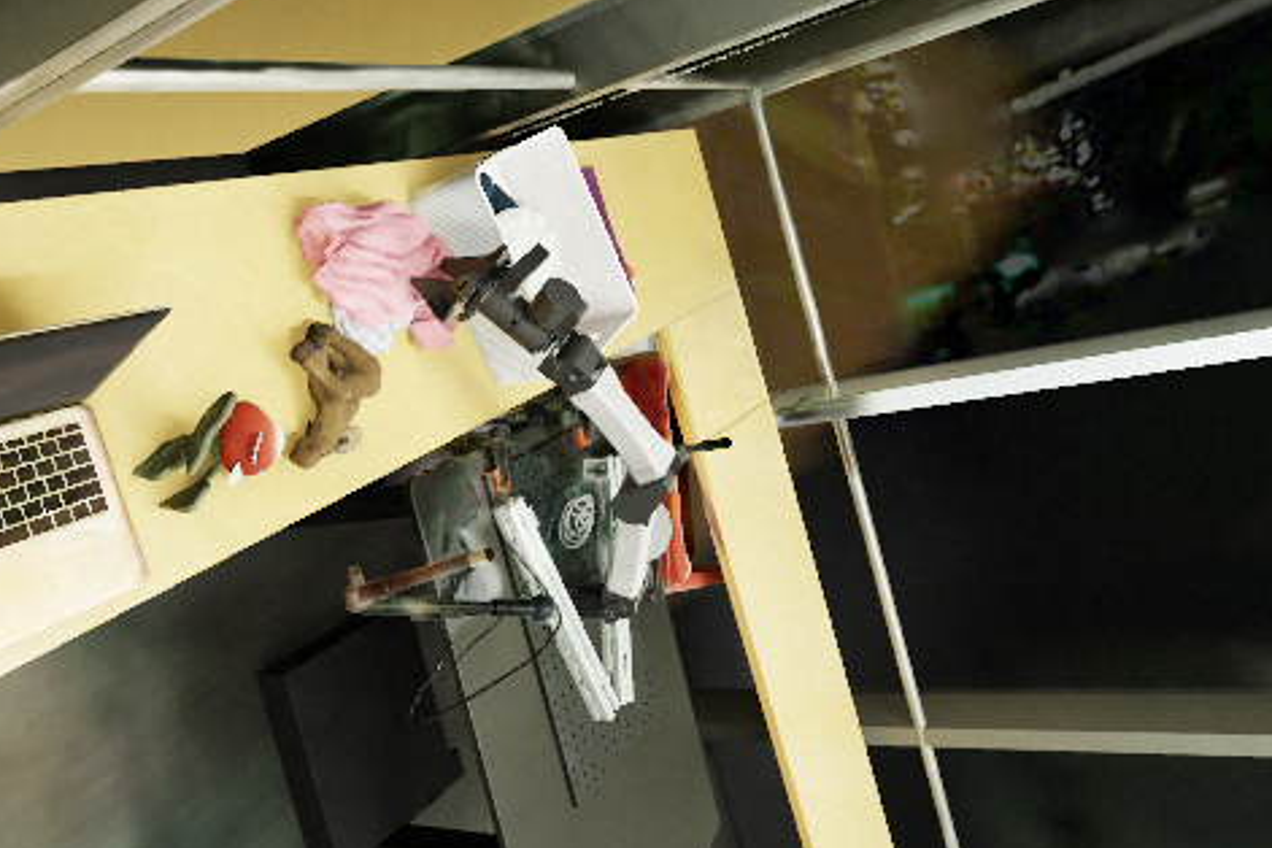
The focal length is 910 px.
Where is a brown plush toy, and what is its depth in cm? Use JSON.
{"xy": [336, 417], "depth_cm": 122.3}
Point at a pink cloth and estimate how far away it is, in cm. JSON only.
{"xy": [371, 274], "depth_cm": 128.0}
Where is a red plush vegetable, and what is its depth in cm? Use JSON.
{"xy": [244, 455], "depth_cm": 109.9}
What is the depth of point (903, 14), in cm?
231.3
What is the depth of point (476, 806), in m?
2.377
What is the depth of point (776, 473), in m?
2.576
